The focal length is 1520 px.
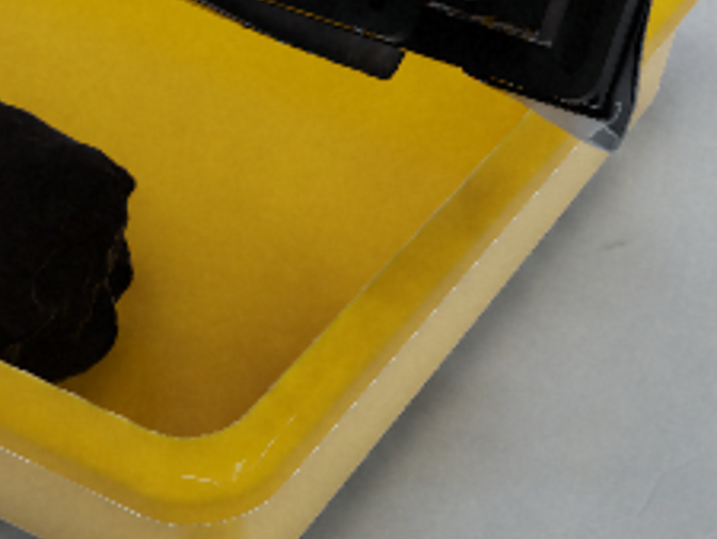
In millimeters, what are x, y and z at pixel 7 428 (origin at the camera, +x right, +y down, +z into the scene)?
(-58, 27, 268)

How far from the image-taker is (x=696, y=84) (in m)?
0.450

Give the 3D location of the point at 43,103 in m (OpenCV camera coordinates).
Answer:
(-0.086, -0.046, 0.439)

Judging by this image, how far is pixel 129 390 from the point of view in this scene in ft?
1.174

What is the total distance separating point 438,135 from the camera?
0.428m

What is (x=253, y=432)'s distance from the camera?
10.32 inches

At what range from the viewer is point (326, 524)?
33.1 centimetres

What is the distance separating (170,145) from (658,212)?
0.134 metres

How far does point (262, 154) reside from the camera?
0.422m

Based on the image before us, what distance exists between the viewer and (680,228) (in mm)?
401

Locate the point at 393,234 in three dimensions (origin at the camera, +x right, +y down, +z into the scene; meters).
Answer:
(0.009, -0.009, 0.397)

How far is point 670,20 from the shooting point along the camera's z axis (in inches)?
14.37

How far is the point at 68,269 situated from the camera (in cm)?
34.2
